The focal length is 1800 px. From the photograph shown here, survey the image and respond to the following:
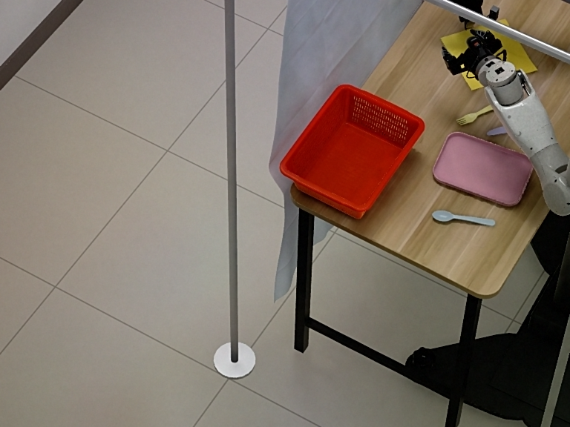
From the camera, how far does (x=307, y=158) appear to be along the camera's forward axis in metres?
4.595

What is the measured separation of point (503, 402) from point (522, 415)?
0.211 ft

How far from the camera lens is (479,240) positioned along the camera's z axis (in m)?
4.501

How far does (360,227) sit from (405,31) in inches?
26.66

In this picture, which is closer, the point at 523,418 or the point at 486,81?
the point at 486,81

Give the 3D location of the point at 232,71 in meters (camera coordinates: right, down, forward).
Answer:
(-0.120, -0.325, 4.120)

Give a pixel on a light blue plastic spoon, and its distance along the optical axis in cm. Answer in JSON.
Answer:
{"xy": [440, 216], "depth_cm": 454.1}

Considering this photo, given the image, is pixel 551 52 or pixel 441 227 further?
pixel 441 227

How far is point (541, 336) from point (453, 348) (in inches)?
10.14

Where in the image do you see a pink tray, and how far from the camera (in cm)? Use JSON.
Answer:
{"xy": [490, 163], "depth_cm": 464.2}

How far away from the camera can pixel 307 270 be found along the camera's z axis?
4838mm

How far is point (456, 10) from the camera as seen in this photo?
355.7 cm

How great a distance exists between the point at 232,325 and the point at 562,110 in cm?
107.3

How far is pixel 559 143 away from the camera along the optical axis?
15.388 feet

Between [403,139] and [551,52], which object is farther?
[403,139]

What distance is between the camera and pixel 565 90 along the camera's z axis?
15.746 ft

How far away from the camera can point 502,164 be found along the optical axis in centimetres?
464.0

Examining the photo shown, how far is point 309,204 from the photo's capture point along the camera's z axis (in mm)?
4561

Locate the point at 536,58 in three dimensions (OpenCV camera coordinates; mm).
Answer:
(678, -419, 4865)

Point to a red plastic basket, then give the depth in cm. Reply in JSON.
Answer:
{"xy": [347, 153], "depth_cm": 465.5}
